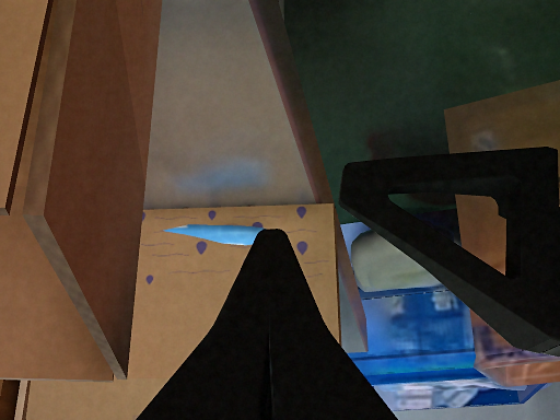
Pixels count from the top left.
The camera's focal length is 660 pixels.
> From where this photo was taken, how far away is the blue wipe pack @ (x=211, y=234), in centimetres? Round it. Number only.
39
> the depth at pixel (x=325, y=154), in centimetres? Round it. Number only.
177
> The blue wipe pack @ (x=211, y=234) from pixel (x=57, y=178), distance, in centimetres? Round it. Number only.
32
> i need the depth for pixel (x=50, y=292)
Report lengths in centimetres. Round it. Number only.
14
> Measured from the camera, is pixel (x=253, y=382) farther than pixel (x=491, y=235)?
no
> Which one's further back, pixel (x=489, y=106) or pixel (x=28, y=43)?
pixel (x=489, y=106)
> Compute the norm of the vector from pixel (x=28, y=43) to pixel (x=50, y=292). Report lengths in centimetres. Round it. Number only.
9
